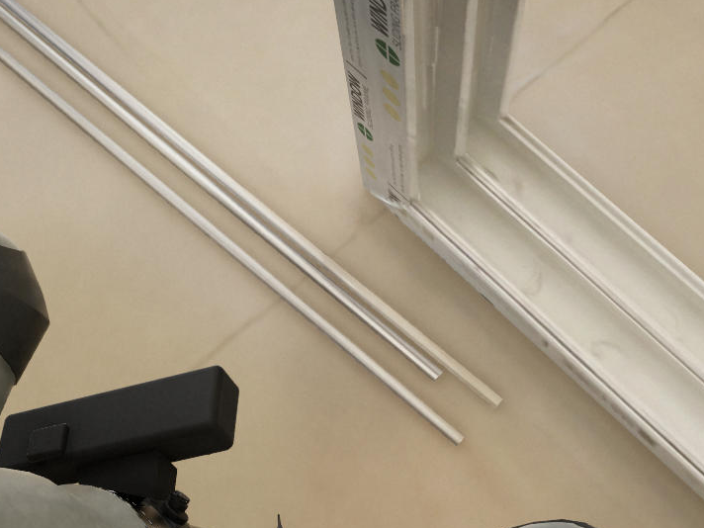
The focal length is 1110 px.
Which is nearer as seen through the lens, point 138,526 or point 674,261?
point 138,526

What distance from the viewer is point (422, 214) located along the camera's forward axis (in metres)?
0.74

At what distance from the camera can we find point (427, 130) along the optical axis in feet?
2.38

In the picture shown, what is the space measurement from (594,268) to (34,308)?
39.4cm

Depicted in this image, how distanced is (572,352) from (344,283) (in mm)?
168

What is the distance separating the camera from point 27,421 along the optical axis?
54.7cm

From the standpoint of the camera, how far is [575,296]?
73.8cm

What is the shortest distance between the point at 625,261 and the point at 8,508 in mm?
482

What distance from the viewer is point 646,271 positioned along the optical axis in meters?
0.74

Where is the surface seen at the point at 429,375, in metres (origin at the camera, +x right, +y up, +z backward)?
(0.053, -0.076, -0.755)

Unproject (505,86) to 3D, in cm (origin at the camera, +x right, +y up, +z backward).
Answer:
(9.7, 11.2, -70.5)

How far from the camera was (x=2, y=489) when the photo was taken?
1.251 feet

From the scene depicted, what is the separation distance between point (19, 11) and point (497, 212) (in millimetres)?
398

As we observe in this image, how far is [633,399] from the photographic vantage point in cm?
69.3

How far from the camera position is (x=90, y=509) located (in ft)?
1.41

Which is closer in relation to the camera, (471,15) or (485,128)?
(471,15)

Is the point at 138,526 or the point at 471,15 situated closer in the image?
the point at 138,526
